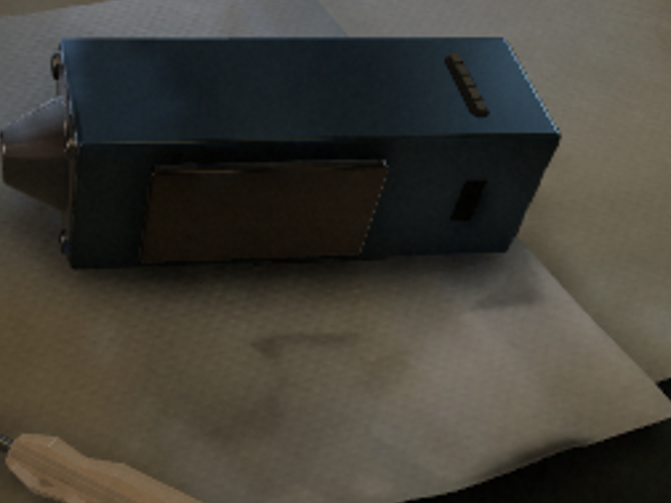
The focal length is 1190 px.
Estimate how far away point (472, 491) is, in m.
0.29
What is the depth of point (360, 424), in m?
0.29
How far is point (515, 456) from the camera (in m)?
0.28
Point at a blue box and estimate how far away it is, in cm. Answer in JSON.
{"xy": [217, 176], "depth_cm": 28.6}
